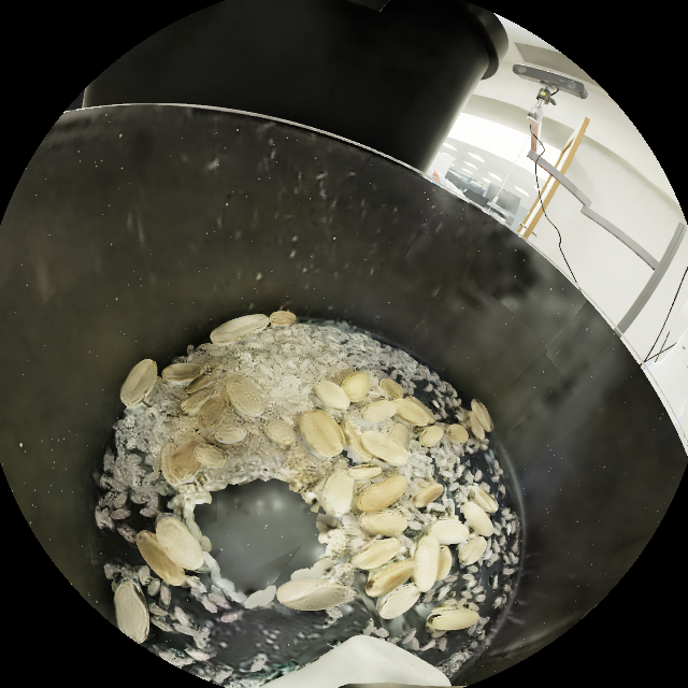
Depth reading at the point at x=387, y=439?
7.0 centimeters
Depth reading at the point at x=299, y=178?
6.5 centimeters
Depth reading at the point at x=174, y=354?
7.2 centimeters
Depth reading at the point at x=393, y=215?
8.2 centimeters
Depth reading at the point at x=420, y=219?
8.3 centimeters
